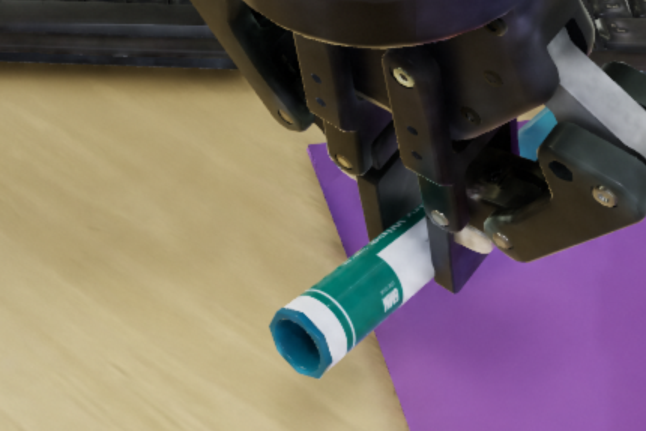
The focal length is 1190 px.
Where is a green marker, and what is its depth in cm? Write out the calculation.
Pixel: (382, 290)
Endpoints: (339, 265), (386, 318)
Apparent size = sqrt((386 - 339)**2 + (318 - 265)**2) = 71 px
Physical size ~ 1.8 cm
Depth = focal length * physical size / apparent size = 1190 * 1.8 / 71 = 30.2 cm
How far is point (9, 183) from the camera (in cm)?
46.0
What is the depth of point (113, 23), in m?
0.52
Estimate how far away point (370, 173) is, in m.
0.31
